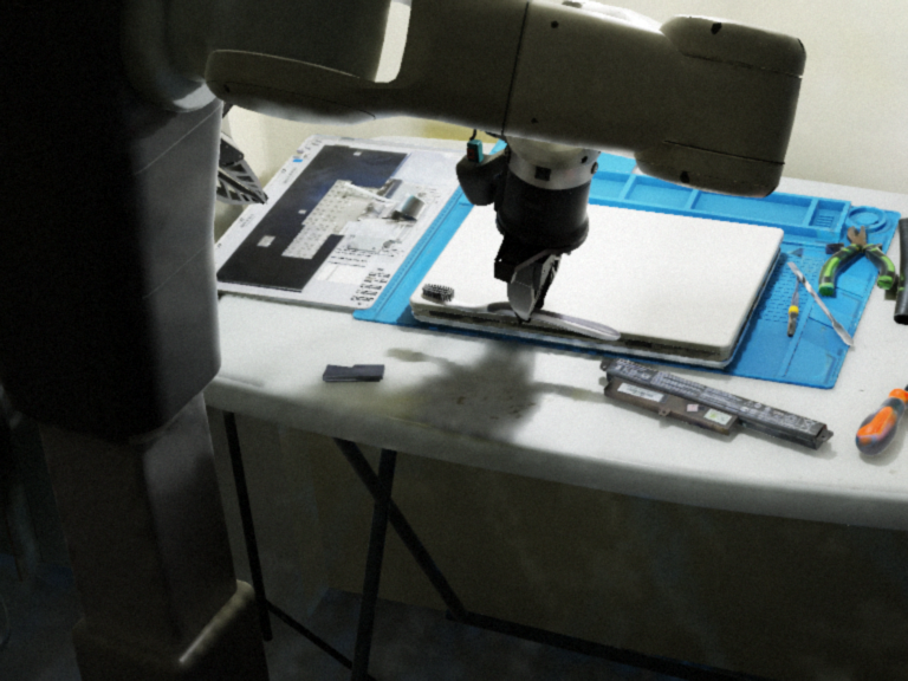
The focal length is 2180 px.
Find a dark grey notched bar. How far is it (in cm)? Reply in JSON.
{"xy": [335, 370], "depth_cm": 197.5}
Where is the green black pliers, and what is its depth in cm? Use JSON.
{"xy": [889, 272], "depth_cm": 200.0}
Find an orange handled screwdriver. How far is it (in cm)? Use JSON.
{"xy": [888, 415], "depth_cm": 182.2}
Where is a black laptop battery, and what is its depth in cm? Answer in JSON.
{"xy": [719, 410], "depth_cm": 186.4}
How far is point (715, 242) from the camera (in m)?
2.05
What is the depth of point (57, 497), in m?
1.74
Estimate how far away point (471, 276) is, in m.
2.04
